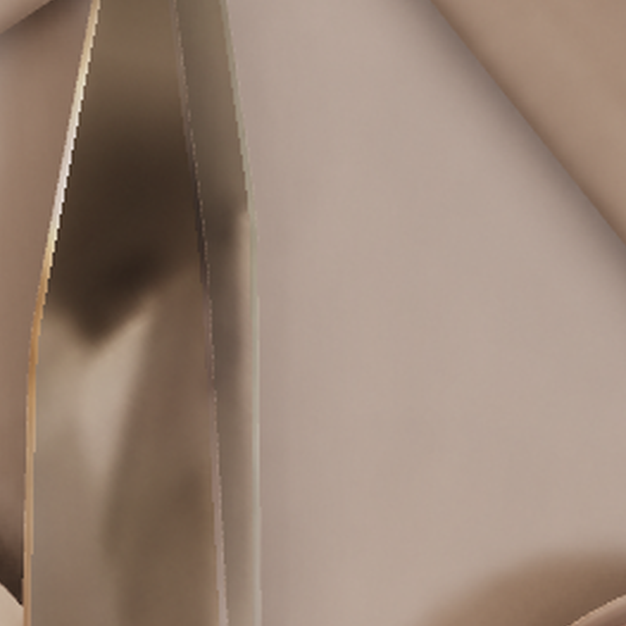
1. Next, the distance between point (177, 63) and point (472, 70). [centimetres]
6.9
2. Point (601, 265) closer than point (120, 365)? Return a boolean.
false
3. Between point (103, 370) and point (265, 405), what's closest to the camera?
point (103, 370)
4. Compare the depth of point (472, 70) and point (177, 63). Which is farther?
point (472, 70)
